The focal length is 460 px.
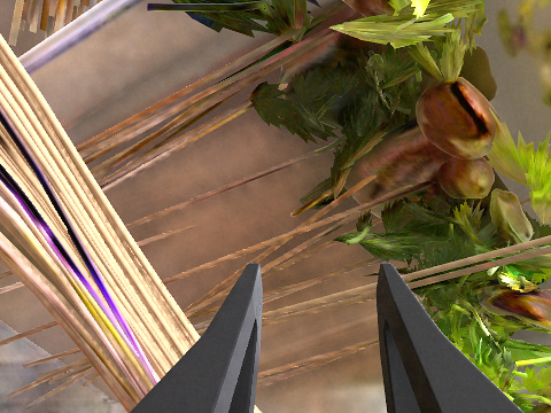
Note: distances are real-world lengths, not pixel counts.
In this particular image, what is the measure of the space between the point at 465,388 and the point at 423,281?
126 mm

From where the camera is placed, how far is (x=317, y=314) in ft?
0.95

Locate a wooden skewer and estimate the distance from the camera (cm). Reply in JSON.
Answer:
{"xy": [526, 255], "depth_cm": 17.9}

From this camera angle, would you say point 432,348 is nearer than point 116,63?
Yes

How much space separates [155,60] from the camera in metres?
0.23

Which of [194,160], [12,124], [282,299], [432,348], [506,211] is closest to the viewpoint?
[432,348]

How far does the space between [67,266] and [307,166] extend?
0.12 m

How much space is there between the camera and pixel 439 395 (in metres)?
0.08

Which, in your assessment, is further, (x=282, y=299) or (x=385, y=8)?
(x=282, y=299)

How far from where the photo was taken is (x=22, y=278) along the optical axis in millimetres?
183

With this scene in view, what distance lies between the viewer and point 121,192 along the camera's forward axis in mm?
257

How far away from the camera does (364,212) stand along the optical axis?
226mm

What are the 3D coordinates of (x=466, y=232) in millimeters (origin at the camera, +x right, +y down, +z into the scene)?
(92, 12, 213)

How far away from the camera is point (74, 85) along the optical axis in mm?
210

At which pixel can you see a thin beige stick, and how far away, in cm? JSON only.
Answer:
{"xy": [13, 31], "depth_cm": 18.9}

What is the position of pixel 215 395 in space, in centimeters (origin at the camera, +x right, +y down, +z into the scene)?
(-1.0, 3.3, 8.0)

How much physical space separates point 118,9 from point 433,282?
0.17 metres

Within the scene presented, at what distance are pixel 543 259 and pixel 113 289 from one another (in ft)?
0.61

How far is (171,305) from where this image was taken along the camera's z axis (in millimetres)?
198
